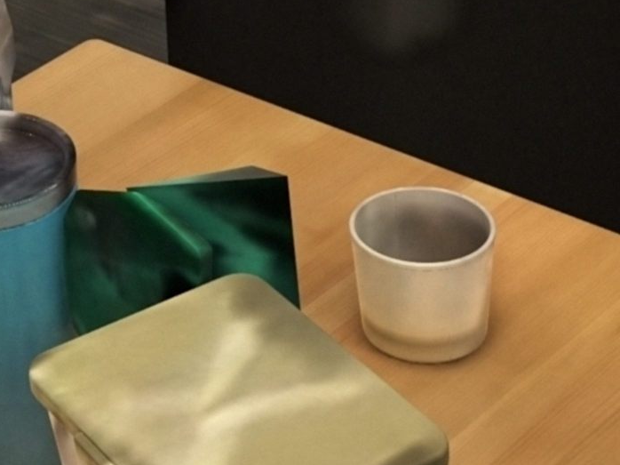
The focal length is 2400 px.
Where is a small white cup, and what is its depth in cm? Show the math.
Position in the image: (416, 235)
Endpoints: (422, 186), (422, 362)
Span in pixels = 362 - 186 = 176 px
Physical span ~ 9.6 cm
Depth = focal length * physical span / span in pixels = 2400 * 9.6 / 176 = 130.9 cm
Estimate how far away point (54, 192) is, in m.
1.110
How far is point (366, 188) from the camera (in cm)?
140.9
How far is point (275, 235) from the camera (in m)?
1.076
